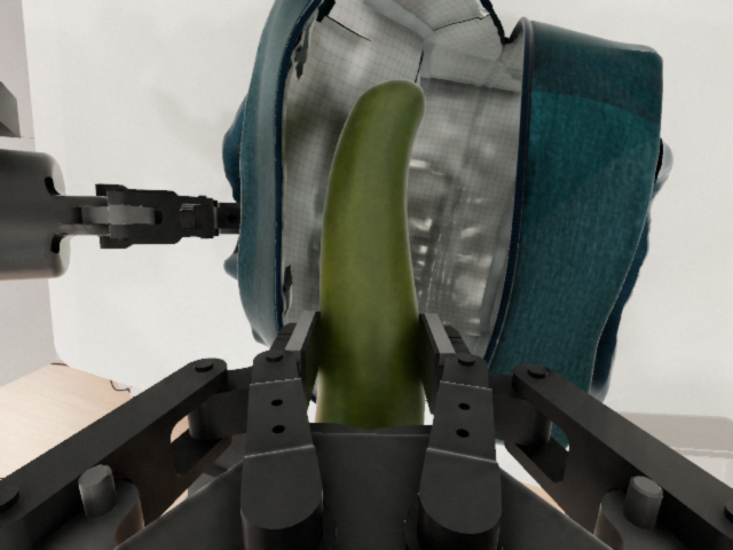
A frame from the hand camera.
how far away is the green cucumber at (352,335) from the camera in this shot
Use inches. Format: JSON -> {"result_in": 5.5}
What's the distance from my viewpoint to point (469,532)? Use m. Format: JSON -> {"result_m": 0.052}
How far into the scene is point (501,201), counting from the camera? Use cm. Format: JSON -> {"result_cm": 31.3}
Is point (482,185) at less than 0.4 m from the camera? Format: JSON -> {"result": true}
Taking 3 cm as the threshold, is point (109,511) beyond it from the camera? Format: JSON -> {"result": true}
